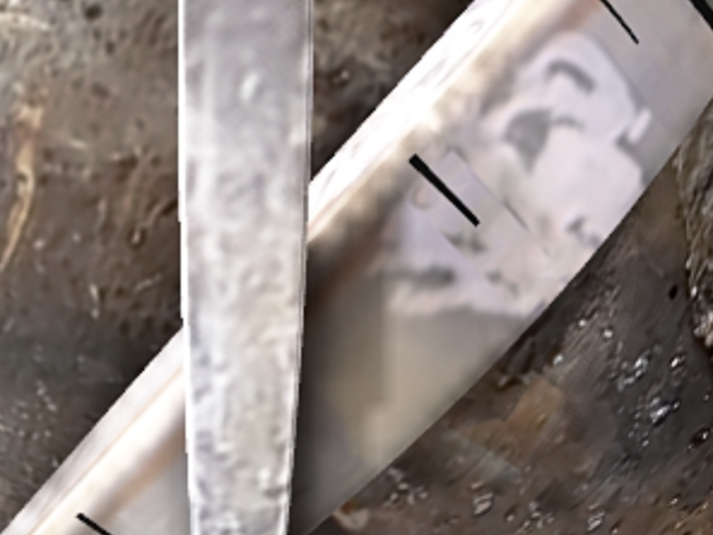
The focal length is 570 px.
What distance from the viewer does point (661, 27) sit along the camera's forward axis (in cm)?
10.6

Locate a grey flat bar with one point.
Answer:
(251,189)

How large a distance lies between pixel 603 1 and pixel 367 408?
0.096m

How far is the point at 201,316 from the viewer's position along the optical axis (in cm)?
9.4

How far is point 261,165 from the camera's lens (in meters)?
0.090

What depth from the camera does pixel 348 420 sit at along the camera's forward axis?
0.114 metres

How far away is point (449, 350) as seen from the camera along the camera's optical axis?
114 millimetres

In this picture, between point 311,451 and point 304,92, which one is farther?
point 311,451

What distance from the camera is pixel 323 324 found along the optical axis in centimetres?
10.8

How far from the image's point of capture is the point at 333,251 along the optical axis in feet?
0.342

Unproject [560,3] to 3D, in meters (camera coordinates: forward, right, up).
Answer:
(0.100, 0.042, 0.051)

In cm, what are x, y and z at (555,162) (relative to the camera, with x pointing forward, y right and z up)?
(10.8, 4.0, 2.0)

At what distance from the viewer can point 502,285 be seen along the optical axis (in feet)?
0.370

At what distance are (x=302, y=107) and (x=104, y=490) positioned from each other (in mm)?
89

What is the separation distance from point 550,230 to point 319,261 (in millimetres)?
47

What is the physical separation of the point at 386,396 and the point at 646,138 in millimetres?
78

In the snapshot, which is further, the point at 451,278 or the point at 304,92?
the point at 451,278
